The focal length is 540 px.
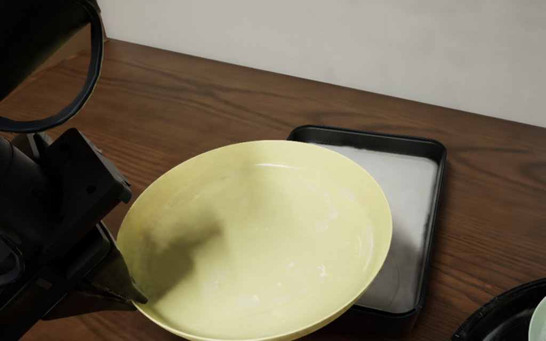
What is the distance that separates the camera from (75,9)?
0.697 ft

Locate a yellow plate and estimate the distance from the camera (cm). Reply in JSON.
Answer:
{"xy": [282, 275], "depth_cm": 34.9}

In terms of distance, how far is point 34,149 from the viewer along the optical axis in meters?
0.293

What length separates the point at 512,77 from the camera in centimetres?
70.2

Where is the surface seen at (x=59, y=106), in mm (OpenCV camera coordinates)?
(-336, -100, 855)

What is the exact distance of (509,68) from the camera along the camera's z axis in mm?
698

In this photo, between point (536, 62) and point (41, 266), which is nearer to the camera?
point (41, 266)

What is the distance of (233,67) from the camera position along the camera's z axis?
92.8cm

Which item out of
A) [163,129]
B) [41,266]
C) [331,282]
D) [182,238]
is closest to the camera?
[41,266]

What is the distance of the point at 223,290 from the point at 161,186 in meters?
0.107

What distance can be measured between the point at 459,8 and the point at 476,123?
15.5cm

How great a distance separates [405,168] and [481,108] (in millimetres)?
195

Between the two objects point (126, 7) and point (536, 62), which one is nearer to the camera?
point (536, 62)

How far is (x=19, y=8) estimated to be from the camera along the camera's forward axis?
0.198 metres

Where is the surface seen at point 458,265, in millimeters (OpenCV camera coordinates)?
(181, 92, 530)

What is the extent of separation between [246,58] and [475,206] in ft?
1.570

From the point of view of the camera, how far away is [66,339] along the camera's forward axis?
1.606 feet

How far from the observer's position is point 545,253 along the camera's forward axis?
0.535m
